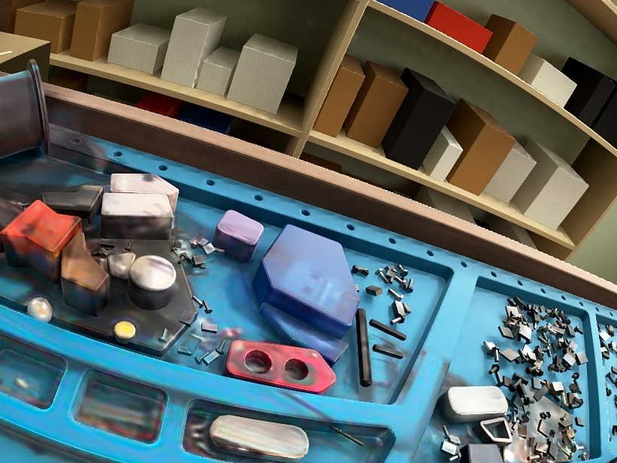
the small silver bar at (x=265, y=437) further than 1 in from cam
Answer: Yes
Work out how far the blue hexagonal block at (x=300, y=270) is from the camera's viewpoint.
Answer: The depth is 3.6 in.
Give me the depth of the short metallic cylinder at (x=155, y=293).
Answer: Estimated at 2.8 in.
What is the depth value of the orange block at (x=31, y=238)?
Answer: Approximately 2.5 in.
Using depth, how far is the orange block at (x=31, y=238) from point (x=309, y=39)?
Answer: About 48.3 in apart.
Say the depth of point (x=269, y=230).
Answer: The camera is 4.5 in from point (x=269, y=230).
